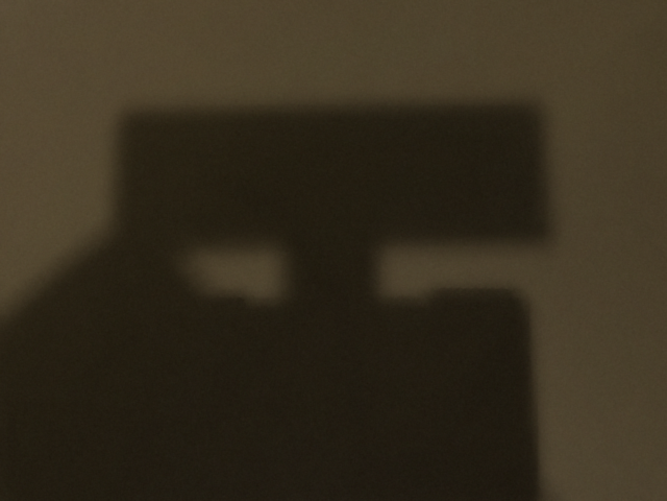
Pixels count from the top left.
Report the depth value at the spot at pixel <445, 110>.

About 18.4 centimetres

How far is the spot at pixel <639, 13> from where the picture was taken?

About 18.9 centimetres

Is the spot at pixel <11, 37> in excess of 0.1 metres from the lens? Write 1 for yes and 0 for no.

1

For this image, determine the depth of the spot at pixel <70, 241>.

About 17.9 centimetres

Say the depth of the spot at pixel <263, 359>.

About 17.1 centimetres

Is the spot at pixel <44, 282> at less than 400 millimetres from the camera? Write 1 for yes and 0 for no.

1

